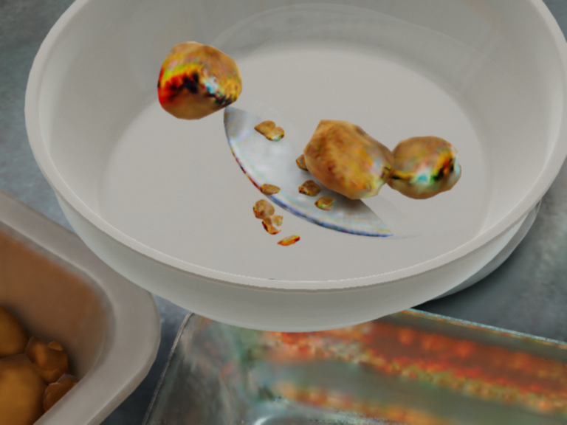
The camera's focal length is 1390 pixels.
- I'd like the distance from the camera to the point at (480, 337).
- About 416 mm.
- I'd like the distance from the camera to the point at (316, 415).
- About 430 mm.
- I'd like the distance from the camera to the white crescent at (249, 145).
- About 459 mm.
